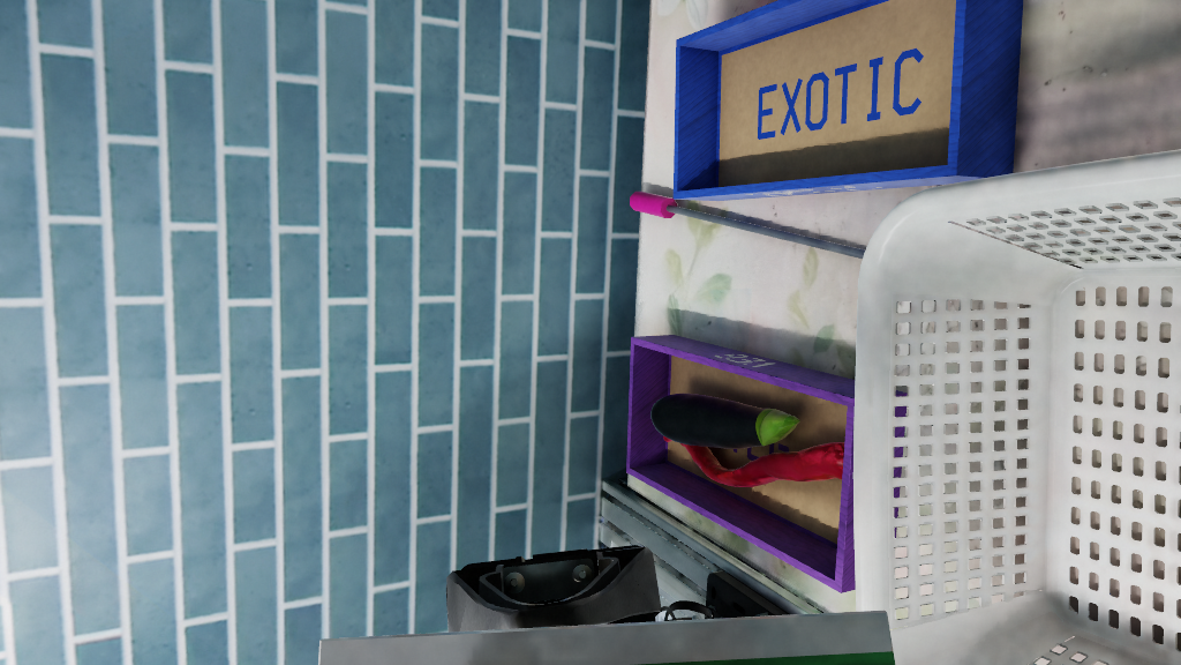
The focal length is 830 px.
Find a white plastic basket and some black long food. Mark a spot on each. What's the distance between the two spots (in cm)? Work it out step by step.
White plastic basket: at (1003, 630), depth ≈ 43.1 cm
Black long food: at (684, 427), depth ≈ 66.9 cm
Difference in the image plane ≈ 16.0 cm
Depth difference = 66.9 − 43.1 = 23.8 cm
Total distance = √(difference in the image plane² + depth difference²) = √(16.0² + 23.8²) = 28.7 cm
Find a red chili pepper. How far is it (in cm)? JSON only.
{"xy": [779, 467], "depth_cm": 59.6}
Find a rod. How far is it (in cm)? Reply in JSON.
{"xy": [667, 209], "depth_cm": 74.4}
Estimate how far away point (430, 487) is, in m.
0.803
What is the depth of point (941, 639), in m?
0.425
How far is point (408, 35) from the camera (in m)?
0.729
